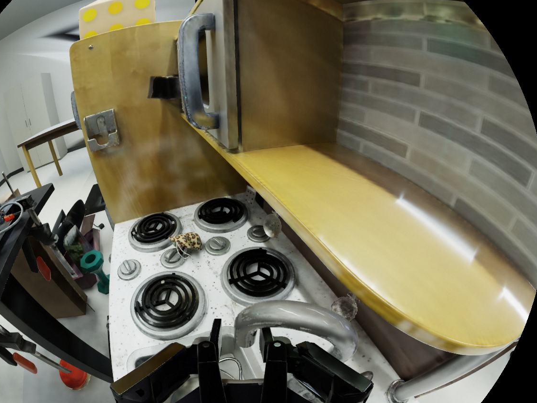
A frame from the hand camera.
To line the gripper up with the microwave door @ 213,111, it needs to move 2.7cm to the left.
The left/right displacement of the spot at pixel 173,253 relative to the tool tip is 12.8cm to the left.
To center on the spot at pixel 375,152, the arm must translate right.
In the pointing direction, the distance still to close between the jaws and the microwave door @ 213,111 is 3.8cm.
The gap between the jaw tips and the spot at pixel 261,239 is about 28.3cm.
